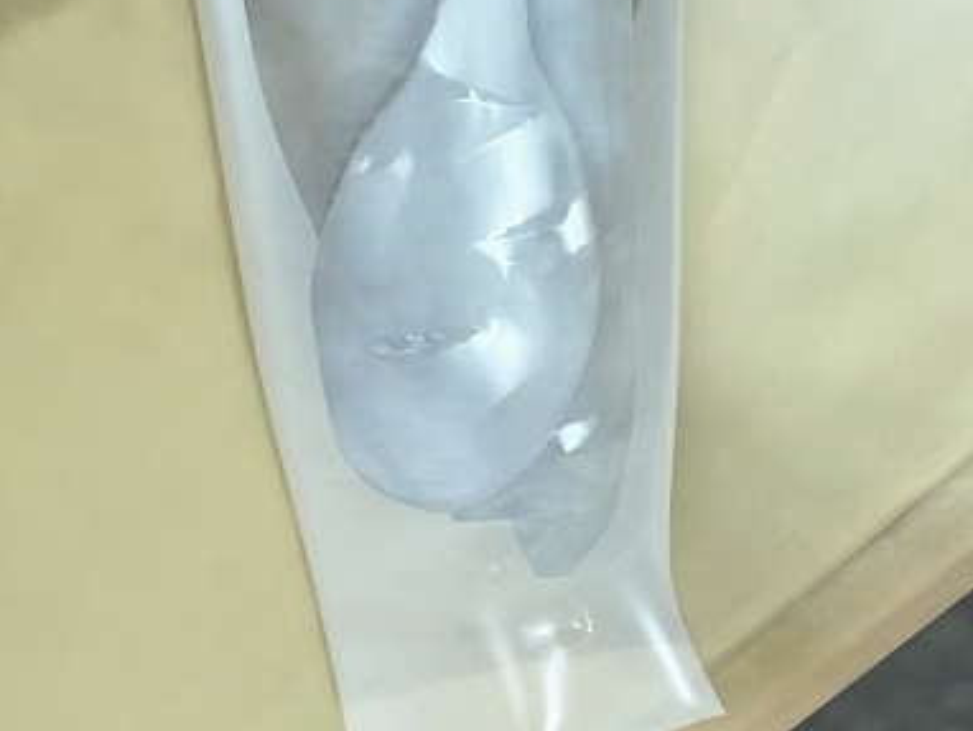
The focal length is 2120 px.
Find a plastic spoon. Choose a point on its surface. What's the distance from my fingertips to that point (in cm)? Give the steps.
Where the fingertips would meet: pixel (243, 725), depth ≈ 13.8 cm
Plastic spoon: pixel (475, 607), depth ≈ 25.8 cm
Ahead = object depth - fingertip depth = 25.8 - 13.8 = 12.0 cm
Right of the fingertips ≈ 2.1 cm
Down from the fingertips ≈ -0.1 cm
Total distance = sqrt(ahead^2 + right^2 + down^2) = sqrt(12.0^2 + 2.1^2 + (-0.1)^2) = 12.2 cm
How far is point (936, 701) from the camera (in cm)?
73.3
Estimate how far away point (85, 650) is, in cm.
28.8
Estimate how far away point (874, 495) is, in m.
0.27
